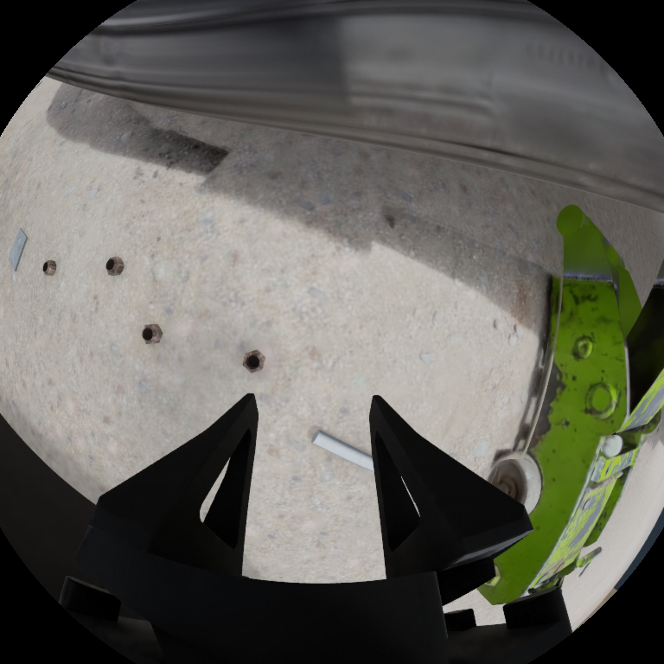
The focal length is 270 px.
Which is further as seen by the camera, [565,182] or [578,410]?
[578,410]

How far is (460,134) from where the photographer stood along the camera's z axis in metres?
0.084

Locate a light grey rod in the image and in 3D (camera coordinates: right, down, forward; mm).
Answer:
(364, 458), at (33, 128, 245)

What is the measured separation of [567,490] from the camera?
19.2 centimetres

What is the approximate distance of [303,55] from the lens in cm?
6.9

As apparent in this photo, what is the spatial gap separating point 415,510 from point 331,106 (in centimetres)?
17.8

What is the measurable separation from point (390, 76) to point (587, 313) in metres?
0.376

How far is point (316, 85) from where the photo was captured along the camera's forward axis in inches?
3.30

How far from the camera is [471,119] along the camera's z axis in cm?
7.2

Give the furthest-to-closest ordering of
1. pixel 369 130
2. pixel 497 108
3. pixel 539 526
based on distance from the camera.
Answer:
pixel 539 526 → pixel 369 130 → pixel 497 108

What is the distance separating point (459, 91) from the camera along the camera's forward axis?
6.2 cm

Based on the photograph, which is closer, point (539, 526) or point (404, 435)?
point (404, 435)

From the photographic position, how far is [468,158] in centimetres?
10.3

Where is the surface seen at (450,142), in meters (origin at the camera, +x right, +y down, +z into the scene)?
(0.055, -0.088, 0.093)

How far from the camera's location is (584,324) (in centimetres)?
24.6

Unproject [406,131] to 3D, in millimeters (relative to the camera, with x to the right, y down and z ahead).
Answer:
(35, -95, 98)

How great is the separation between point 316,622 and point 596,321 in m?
0.408

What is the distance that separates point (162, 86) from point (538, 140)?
20.4 cm
